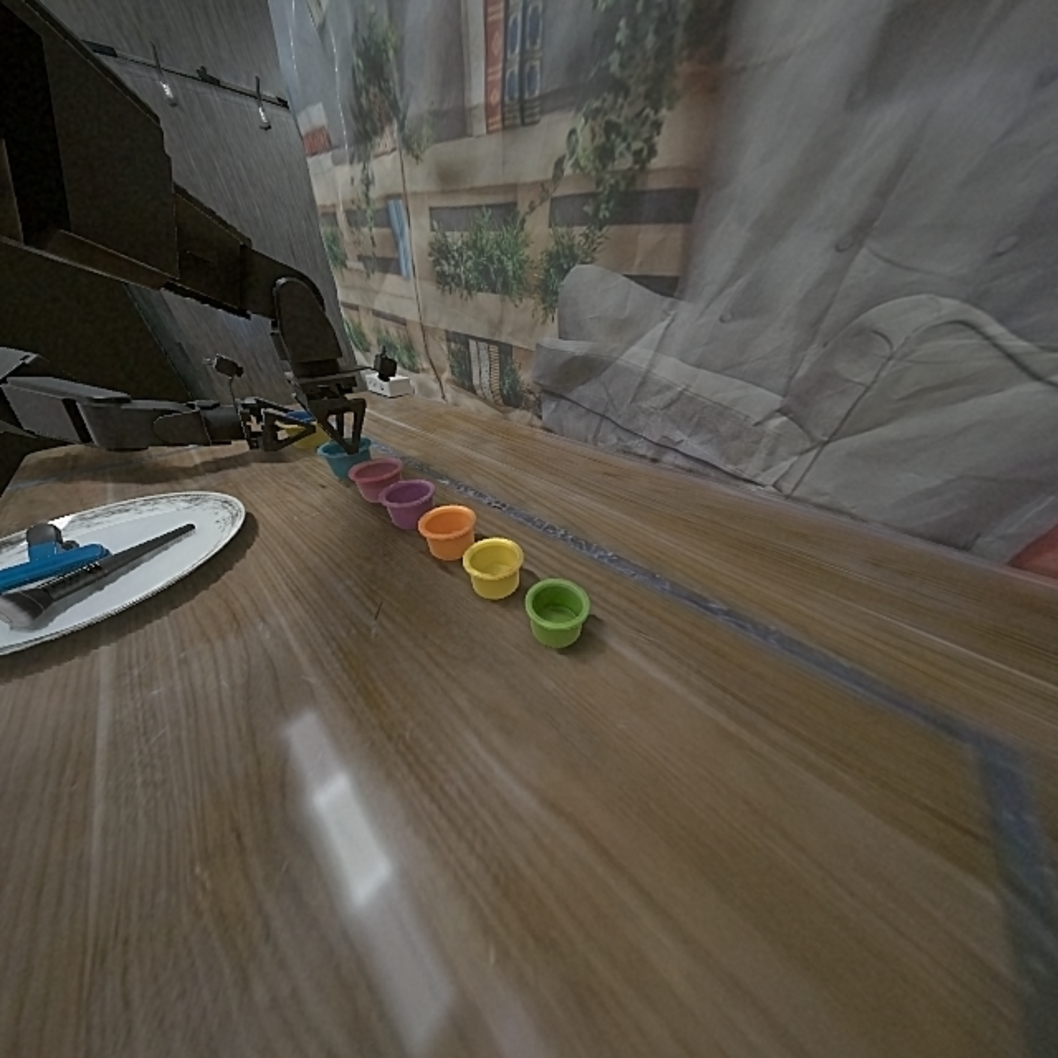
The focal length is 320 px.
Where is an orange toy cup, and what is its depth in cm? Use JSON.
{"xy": [448, 524], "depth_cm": 36.4}
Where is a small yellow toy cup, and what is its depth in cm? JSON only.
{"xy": [503, 576], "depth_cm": 26.7}
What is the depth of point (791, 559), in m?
0.33
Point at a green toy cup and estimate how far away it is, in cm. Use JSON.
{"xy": [556, 607], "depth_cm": 27.6}
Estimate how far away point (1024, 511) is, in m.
0.30
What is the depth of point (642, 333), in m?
0.48
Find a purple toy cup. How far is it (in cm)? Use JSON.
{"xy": [404, 500], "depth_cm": 41.0}
